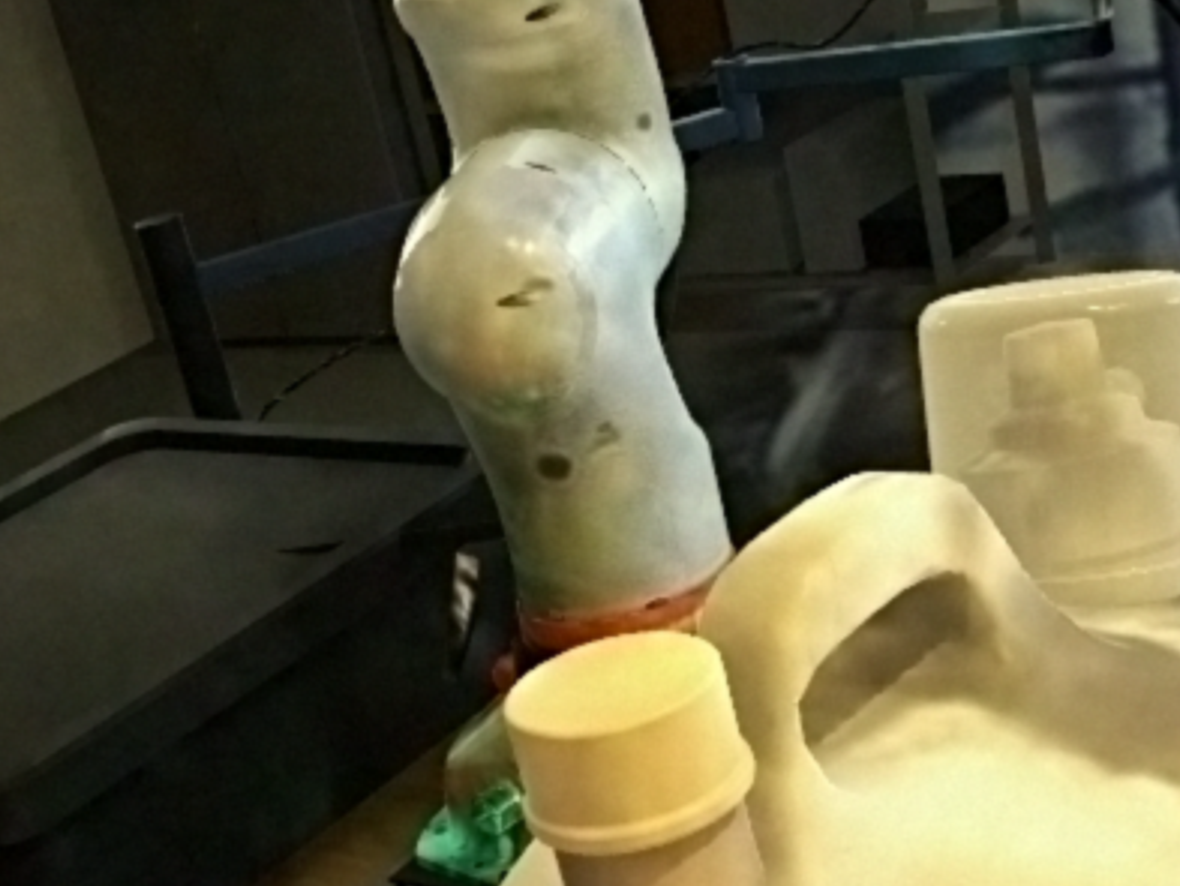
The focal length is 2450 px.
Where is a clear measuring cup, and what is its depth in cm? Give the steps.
Pixel: (1028, 424)
Edge pixels: (1056, 279), (1091, 609)
Apparent span = sqrt((1091 - 1056)^2 + (609 - 279)^2) = 332 px
Actual span: about 7.3 cm
Distance = focal length * actual span / apparent span = 2450 * 7.3 / 332 = 53.9 cm
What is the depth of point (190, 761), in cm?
131.5
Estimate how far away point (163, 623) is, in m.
1.388
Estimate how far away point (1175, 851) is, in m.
0.449
